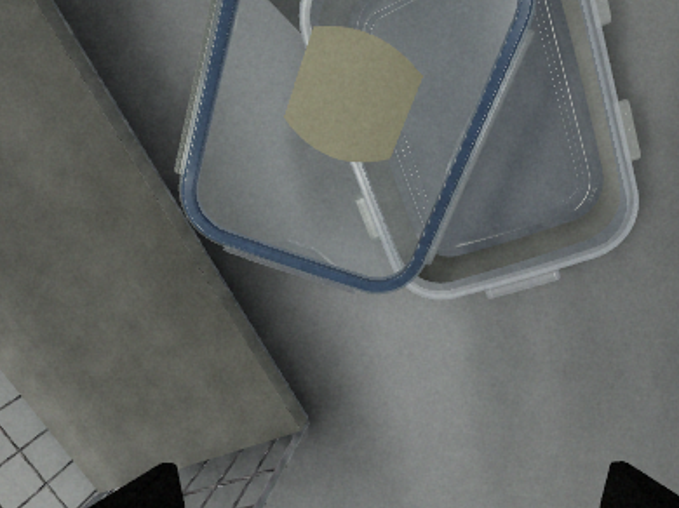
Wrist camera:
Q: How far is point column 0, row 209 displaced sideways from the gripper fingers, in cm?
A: 19 cm left
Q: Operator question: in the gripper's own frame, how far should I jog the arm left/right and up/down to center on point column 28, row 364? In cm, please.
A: 21 cm left; 8 cm down
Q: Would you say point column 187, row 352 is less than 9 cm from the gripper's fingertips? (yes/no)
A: No
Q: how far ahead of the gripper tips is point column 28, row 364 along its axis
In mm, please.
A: 163 mm
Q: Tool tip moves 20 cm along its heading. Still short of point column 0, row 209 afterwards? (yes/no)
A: No
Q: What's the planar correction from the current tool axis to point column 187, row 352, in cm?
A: 11 cm left; 6 cm down
